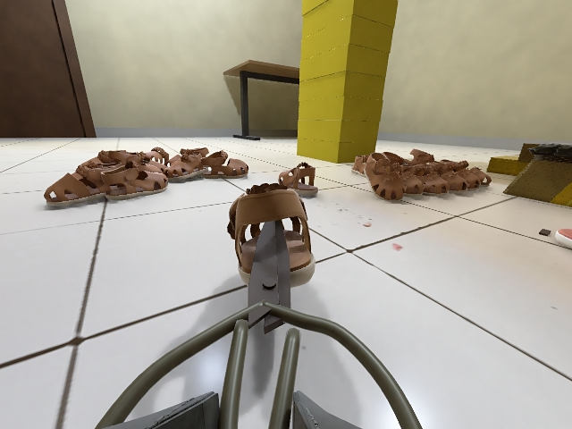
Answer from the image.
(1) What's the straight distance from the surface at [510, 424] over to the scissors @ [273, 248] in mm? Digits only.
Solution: 179
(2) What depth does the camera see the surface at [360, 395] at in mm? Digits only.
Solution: 162
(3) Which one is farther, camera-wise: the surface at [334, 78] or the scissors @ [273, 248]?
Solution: surface at [334, 78]
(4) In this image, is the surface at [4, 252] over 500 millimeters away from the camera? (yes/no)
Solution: No
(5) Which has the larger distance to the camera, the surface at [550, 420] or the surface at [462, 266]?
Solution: surface at [462, 266]
